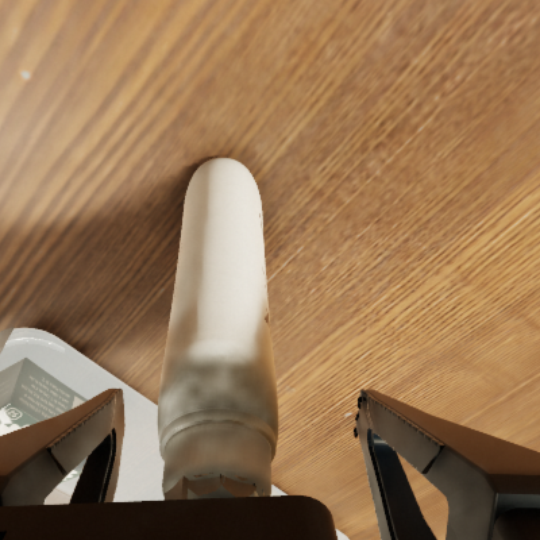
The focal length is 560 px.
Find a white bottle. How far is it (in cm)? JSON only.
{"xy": [228, 375], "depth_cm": 12.9}
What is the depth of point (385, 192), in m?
0.21
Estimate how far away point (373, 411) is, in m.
0.14
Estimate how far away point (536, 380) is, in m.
0.28
